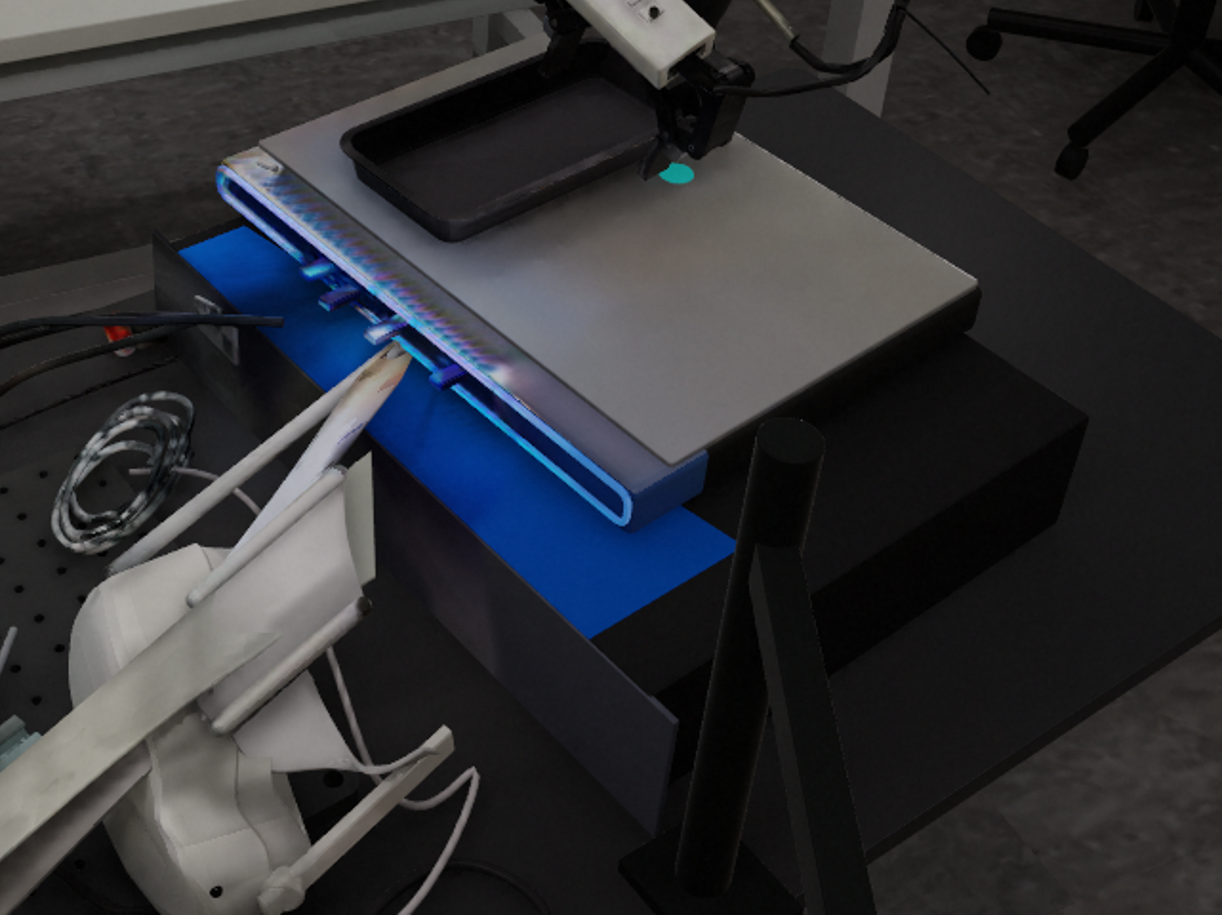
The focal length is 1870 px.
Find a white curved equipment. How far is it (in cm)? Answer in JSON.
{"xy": [149, 759], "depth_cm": 83.8}
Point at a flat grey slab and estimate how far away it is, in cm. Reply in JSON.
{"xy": [609, 273], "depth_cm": 111.7}
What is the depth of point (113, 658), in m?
0.876
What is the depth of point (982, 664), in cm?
105.0
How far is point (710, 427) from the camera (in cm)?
100.8
